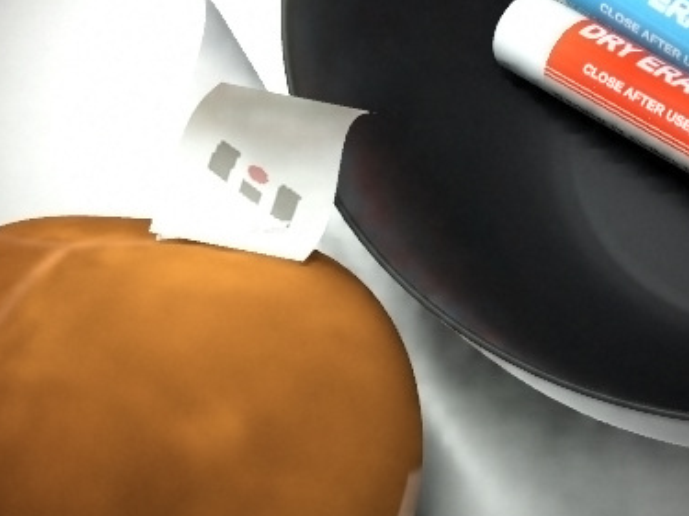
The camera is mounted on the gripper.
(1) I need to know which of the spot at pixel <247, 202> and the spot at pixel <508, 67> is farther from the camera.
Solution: the spot at pixel <508, 67>
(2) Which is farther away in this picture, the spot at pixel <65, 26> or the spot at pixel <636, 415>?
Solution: the spot at pixel <65, 26>
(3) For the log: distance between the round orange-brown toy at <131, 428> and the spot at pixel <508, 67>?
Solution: 12.9 centimetres
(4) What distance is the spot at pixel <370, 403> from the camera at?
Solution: 26.1 centimetres
